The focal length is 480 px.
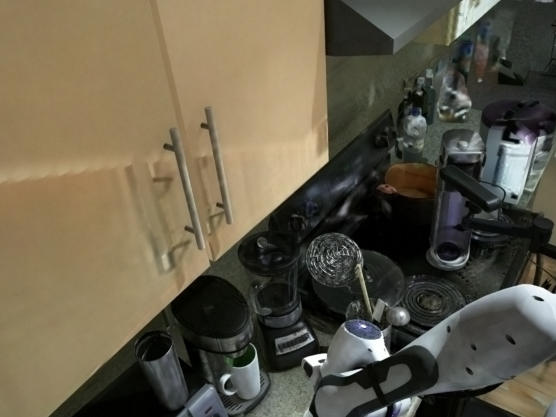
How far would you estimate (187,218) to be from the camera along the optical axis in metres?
0.773

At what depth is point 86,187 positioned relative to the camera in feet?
1.943

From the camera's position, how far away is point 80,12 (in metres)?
0.520

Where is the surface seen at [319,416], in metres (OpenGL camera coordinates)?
(0.070, -0.350, -0.812)

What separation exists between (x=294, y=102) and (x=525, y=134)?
1.162 meters

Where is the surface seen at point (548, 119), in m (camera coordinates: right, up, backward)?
(1.019, 0.336, -1.862)

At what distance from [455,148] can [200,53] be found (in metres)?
0.900

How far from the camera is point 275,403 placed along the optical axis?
1.272 metres

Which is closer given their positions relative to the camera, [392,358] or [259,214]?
[392,358]

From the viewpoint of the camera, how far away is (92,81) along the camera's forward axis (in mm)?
557

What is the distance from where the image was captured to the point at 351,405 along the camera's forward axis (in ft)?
2.517

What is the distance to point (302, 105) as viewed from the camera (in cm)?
95.5

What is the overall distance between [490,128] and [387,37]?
3.267 feet

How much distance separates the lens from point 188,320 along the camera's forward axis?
110.9 centimetres

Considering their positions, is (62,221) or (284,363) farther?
(284,363)

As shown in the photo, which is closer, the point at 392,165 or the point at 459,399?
the point at 459,399

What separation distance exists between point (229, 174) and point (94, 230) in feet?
0.900
